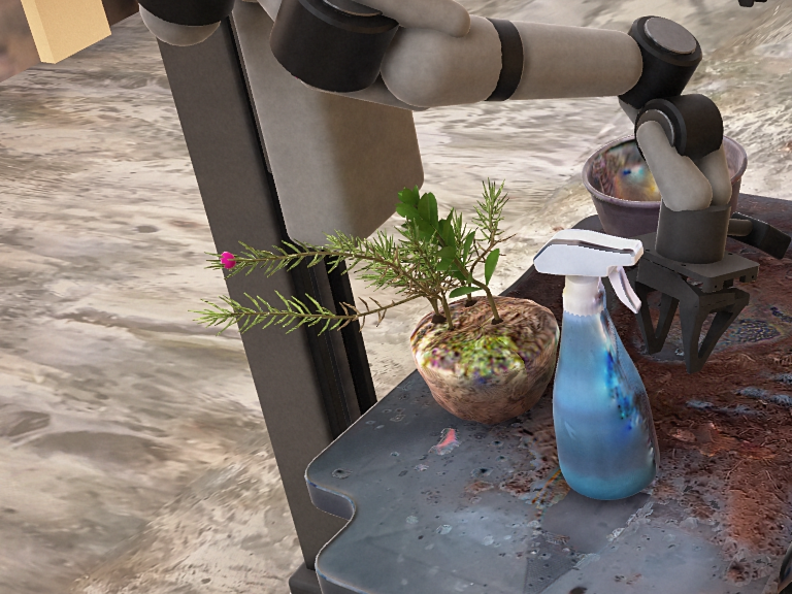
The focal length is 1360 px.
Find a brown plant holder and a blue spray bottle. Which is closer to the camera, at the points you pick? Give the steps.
Brown plant holder: pixel (524, 356), depth ≈ 123.3 cm
Blue spray bottle: pixel (609, 382), depth ≈ 110.9 cm
Comparison: 110.9 < 123.3
Answer: blue spray bottle
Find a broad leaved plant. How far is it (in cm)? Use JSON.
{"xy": [427, 216], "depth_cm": 122.6}
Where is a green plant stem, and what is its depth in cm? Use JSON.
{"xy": [492, 239], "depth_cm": 133.0}
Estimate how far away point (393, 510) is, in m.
1.209
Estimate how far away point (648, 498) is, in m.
1.160
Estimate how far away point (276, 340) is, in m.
1.618
